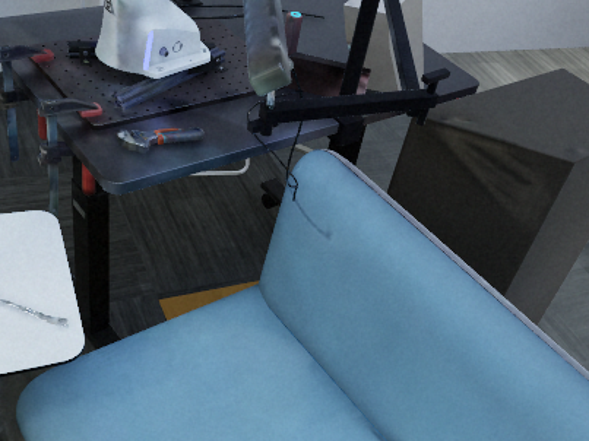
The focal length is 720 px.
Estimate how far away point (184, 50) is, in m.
1.415
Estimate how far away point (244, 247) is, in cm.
228.1
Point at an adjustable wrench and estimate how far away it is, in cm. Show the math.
Location: (142, 145)
Edges: (117, 143), (201, 139)
Size in the image = sqrt((201 - 117)^2 + (143 - 139)^2) = 84 px
Actual size ≈ 15.2 cm
Depth = focal length * actual size / size in the image = 720 * 15.2 / 84 = 130.3 cm
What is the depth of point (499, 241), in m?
1.733
